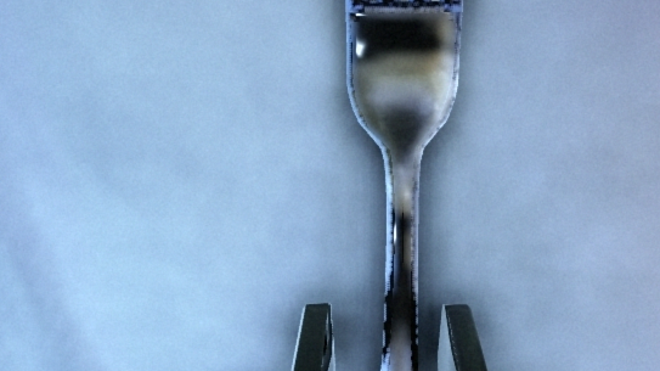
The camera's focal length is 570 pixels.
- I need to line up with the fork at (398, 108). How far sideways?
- 0.1 inches right
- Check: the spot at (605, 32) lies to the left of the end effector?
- no
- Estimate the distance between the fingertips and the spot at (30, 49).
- approx. 4.3 inches
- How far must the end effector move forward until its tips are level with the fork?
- approx. 0.5 inches
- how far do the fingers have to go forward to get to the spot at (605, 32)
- approx. 0.9 inches
